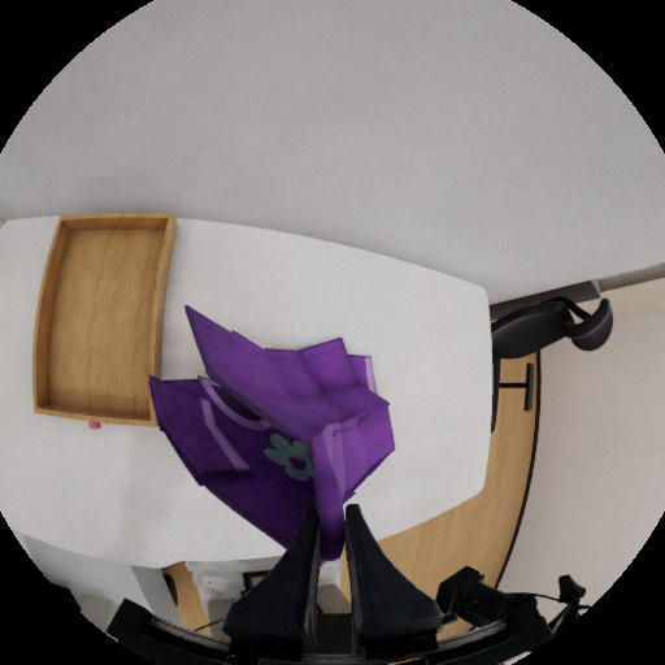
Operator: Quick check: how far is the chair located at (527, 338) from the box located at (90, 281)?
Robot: I'd say 1.402m.
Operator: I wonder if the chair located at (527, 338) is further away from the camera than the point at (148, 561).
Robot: Yes.
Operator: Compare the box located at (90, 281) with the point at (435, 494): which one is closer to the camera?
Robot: I'd say the box located at (90, 281).
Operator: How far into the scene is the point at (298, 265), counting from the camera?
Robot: About 0.418m.
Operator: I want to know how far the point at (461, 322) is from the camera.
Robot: I'd estimate 0.580m.
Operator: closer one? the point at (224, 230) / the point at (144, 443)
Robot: The point at (144, 443) is closest.
